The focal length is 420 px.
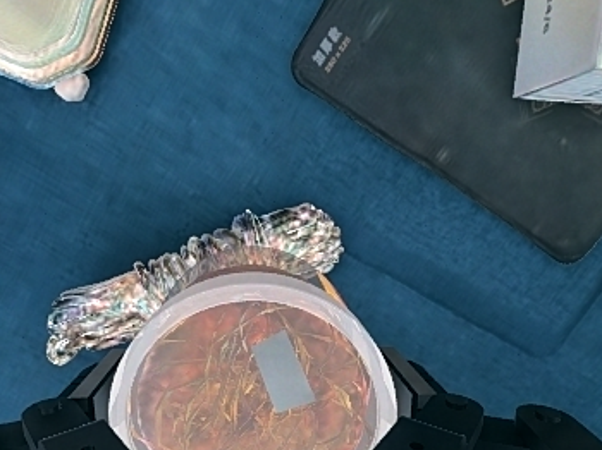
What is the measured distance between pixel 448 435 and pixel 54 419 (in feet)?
0.28

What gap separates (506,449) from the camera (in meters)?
0.09

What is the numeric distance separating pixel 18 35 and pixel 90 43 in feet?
0.11

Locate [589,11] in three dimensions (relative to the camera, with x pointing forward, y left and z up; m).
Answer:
(0.221, -0.126, 0.092)

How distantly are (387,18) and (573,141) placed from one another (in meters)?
0.13

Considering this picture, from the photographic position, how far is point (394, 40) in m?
0.26

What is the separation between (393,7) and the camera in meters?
0.26

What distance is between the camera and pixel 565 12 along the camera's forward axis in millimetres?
236

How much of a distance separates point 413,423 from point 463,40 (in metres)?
0.24

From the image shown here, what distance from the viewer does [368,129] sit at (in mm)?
263

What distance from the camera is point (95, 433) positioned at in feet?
0.24

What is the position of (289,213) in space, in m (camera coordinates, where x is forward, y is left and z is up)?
(0.231, 0.009, 0.003)

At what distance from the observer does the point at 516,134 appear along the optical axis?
27.5 centimetres

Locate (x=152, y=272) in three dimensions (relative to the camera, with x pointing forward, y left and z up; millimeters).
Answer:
(221, 84, -28)

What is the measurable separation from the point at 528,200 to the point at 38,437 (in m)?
0.28

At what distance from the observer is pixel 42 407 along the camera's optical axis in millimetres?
86

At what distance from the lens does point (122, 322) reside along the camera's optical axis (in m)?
0.22

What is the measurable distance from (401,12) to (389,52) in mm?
21
